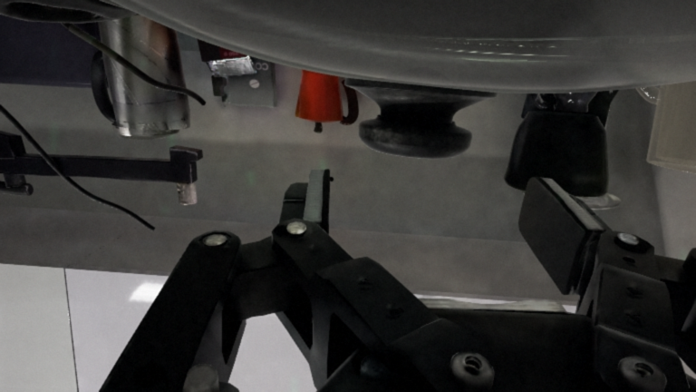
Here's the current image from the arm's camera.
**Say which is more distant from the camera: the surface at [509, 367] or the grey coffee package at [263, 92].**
The grey coffee package at [263, 92].

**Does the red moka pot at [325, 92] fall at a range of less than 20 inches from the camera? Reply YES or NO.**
NO.

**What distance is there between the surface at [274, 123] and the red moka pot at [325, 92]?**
Approximately 8.4 inches.

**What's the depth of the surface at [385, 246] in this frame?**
Approximately 40.8 inches.

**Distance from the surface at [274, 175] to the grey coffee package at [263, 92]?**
Approximately 8.0 inches.

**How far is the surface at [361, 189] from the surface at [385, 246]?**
Approximately 6.2 inches.

